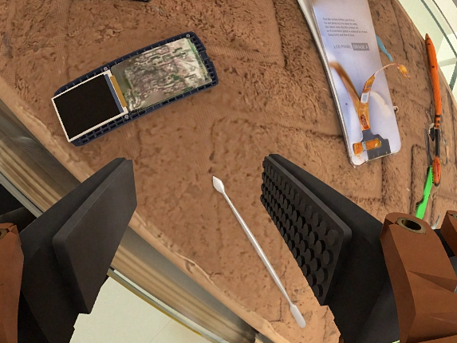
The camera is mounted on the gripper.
How far do I shift left or right to line up with point x=301, y=305?
0.098 m right.
In the wrist camera image, what side-to-side and up-down translation aligns the tool tip with the silver metal spudger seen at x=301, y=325?
Go 0.101 m right and 0.160 m down.
How far left or right, up or down, and forward or back must the fingertips move to reach point x=308, y=136?
You'd move 0.091 m right, 0.007 m up and 0.095 m forward.
Guess how far the dark blue phone chassis is from the lens.
Its depth is about 0.167 m.
Would the tool's pointing direction hit within 0.026 m of the dark blue phone chassis? (Y/N)
N
What depth does the camera see the silver metal spudger at?
Roughly 0.223 m from the viewpoint.
